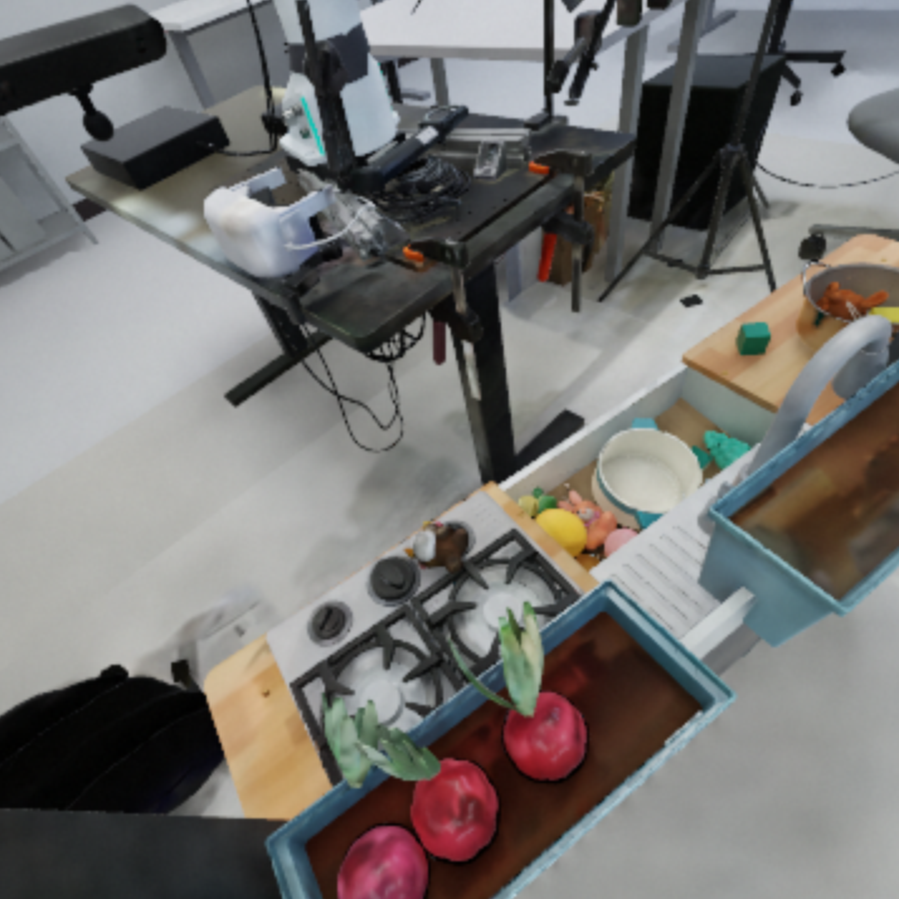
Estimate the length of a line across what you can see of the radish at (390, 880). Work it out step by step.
Real span ≈ 4.8 cm
Edges: (337, 880), (427, 880)
Span in the image = 427 − 337 = 90 px
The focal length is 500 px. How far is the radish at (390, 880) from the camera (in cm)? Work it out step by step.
Distance = focal length × real span / span in the image = 500 × 4.8 / 90 = 26.7 cm
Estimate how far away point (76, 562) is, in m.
1.426
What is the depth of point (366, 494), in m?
1.384
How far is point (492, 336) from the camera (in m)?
0.924
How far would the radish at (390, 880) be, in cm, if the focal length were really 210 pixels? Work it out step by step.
Distance = focal length × real span / span in the image = 210 × 4.8 / 90 = 11.2 cm
